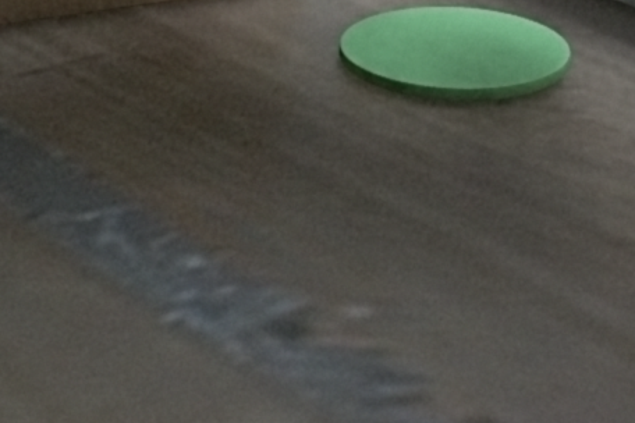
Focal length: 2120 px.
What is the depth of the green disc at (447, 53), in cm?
39.6
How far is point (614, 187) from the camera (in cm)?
35.0
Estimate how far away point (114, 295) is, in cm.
31.1
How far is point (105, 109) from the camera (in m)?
0.376
